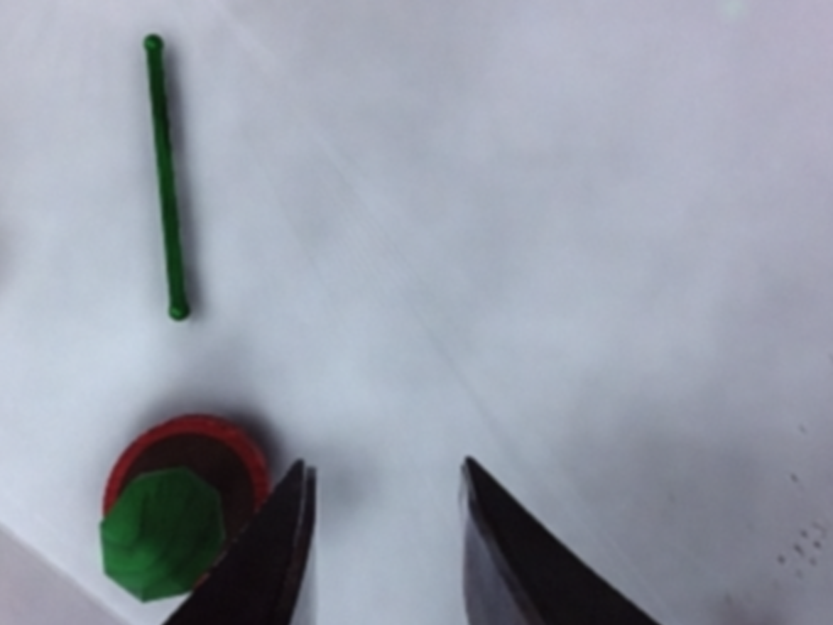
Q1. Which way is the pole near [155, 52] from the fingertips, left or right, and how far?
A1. Around 6 cm left.

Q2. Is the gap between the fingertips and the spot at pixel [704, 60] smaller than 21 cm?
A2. Yep

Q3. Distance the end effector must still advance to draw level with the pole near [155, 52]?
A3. The pole near [155, 52] is 9 cm ahead.

